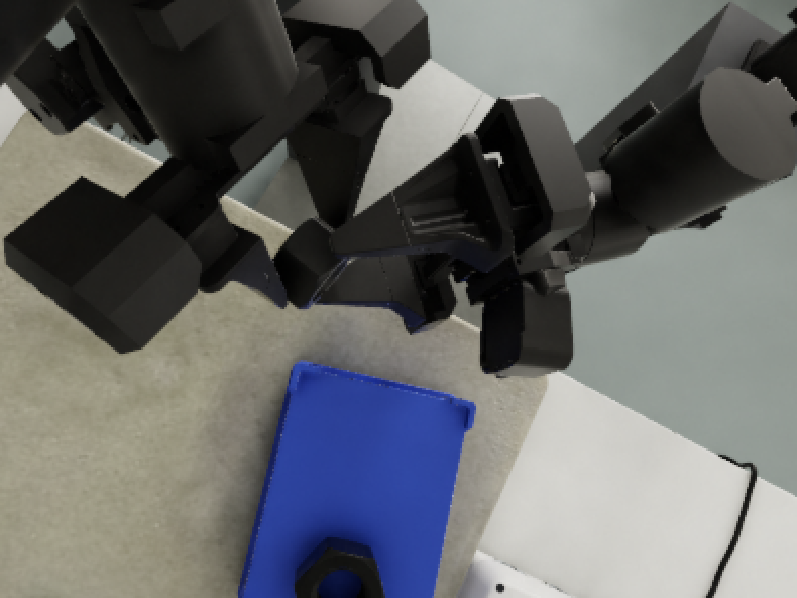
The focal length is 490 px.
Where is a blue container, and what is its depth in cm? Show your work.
Location: (394, 473)
Opposite edges: (260, 497), (445, 534)
Span in the image = √((445 - 260)² + (534 - 497)²) = 189 px
Real span ≈ 14.7 cm
Distance from the camera = focal length × real span / span in the image = 490 × 14.7 / 189 = 38.1 cm
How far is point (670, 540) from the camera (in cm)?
49.8
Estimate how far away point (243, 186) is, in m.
1.173
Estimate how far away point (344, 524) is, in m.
0.347
